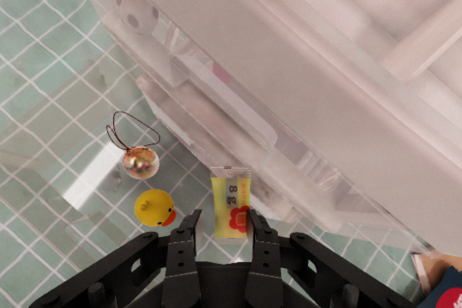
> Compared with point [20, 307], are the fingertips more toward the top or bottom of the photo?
Top.
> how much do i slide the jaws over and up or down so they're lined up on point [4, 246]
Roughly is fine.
Left 26 cm and down 5 cm.
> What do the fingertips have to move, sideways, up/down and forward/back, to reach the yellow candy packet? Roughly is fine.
Right 0 cm, up 2 cm and forward 1 cm.
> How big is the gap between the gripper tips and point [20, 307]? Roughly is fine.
26 cm.
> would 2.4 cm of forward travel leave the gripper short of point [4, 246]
Yes.
